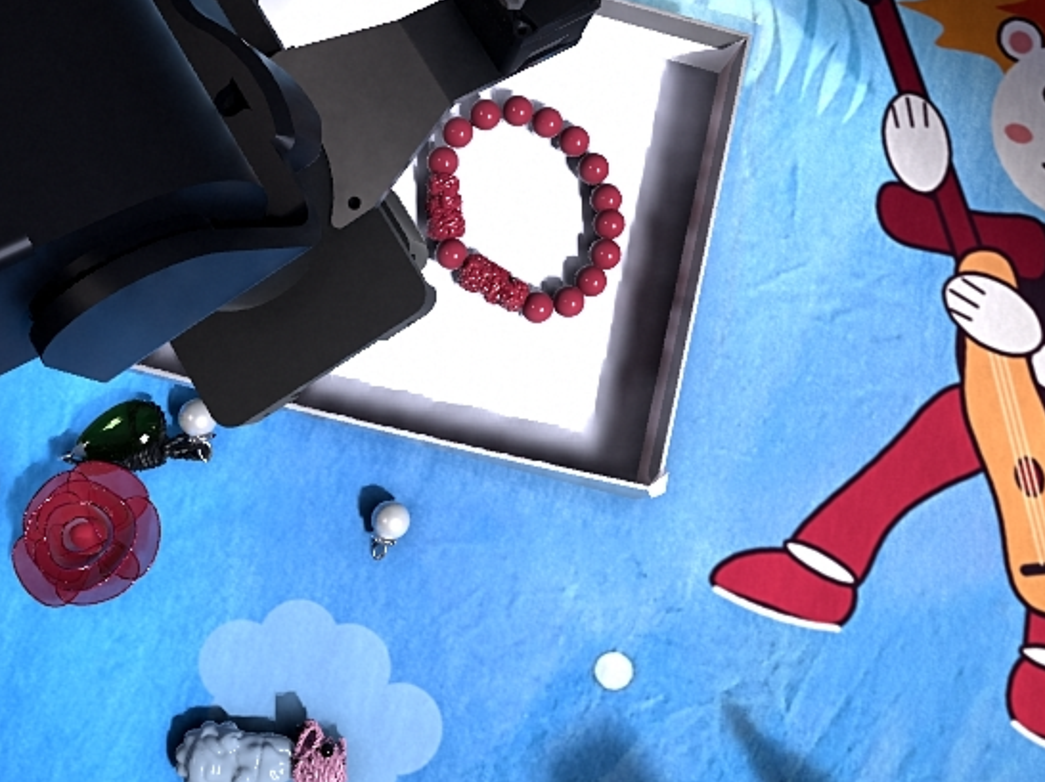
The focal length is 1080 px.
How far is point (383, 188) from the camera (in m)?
0.264
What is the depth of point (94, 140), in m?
0.169
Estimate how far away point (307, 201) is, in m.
0.220
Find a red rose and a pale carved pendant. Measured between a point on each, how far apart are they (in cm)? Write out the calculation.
Red rose: at (73, 559), depth: about 36.2 cm
Pale carved pendant: at (238, 767), depth: about 35.2 cm
Offset in the image plane: about 8.7 cm
Depth offset = 36.2 - 35.2 = 1.0 cm
Total distance = sqrt(offset in the image plane^2 + depth offset^2) = sqrt(8.7^2 + 1.0^2) = 8.8 cm
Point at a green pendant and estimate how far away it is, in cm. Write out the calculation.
Pixel: (117, 438)
Opposite edges: (133, 399), (133, 470)
Size in pixels = 470 - 399 = 71 px
True size: about 2.5 cm
Depth = focal length * true size / size in pixels = 1080 * 2.5 / 71 = 38.0 cm
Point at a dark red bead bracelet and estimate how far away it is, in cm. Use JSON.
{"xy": [596, 165], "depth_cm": 40.5}
